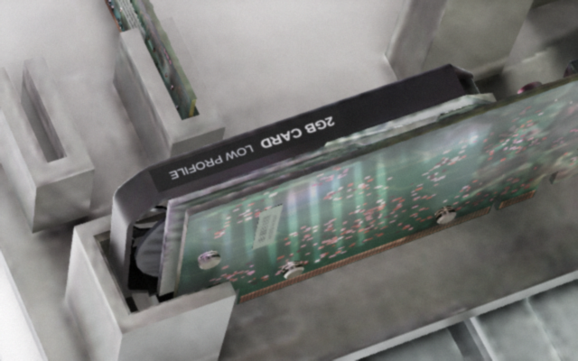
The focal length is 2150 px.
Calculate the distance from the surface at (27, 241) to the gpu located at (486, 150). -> 4.8 inches.
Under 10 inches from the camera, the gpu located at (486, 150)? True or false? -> False.
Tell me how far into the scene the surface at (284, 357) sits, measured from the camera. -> 21.4 inches.
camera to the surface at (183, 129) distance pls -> 21.3 inches.
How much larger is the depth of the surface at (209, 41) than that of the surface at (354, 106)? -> 3.7 inches.
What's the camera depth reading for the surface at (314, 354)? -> 21.4 inches.
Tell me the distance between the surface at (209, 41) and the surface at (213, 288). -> 4.0 inches.
